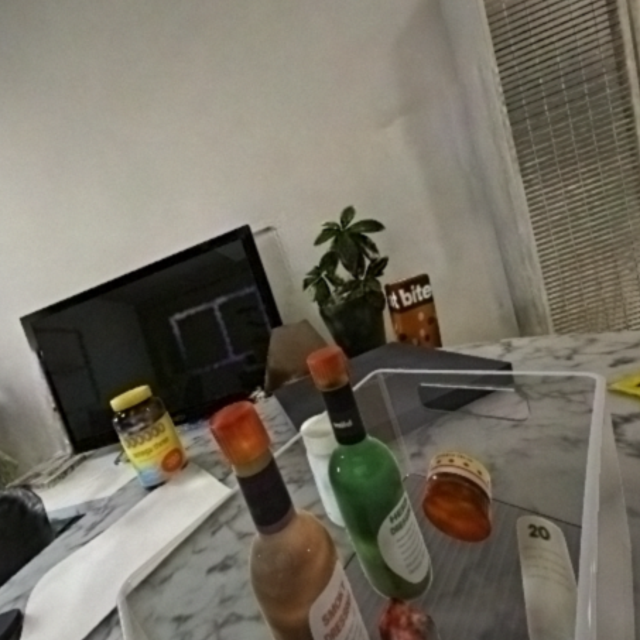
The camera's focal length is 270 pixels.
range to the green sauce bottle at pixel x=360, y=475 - 0.18 m
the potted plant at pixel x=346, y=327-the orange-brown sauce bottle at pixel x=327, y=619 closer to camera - the orange-brown sauce bottle
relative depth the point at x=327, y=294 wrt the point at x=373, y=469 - 0.66 m
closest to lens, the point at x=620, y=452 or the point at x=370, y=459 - the point at x=370, y=459
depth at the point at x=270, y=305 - 0.89 m
